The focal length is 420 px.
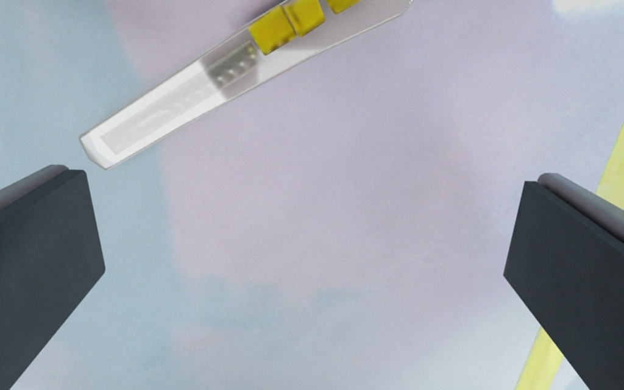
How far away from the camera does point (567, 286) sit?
6.2 cm

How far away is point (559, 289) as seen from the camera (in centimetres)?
6.4

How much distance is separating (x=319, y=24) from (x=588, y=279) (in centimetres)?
11.3

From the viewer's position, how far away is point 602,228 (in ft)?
0.19

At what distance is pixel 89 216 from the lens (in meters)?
0.08

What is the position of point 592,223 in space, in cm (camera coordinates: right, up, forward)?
(4.0, -0.4, 5.9)

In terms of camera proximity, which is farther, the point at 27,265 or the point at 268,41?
the point at 268,41

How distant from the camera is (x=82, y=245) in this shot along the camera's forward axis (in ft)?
0.24

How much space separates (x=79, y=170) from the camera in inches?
2.88

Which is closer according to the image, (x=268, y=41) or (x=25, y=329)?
(x=25, y=329)

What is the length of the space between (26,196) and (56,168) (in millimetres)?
11

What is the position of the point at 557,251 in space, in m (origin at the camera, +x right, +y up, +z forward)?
(0.038, -0.009, 0.065)

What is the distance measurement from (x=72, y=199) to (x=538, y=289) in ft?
0.26

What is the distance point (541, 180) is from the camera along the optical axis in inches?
2.93

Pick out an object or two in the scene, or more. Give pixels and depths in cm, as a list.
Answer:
- utility knife (239, 74): 14.8 cm

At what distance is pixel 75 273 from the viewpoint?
72 millimetres
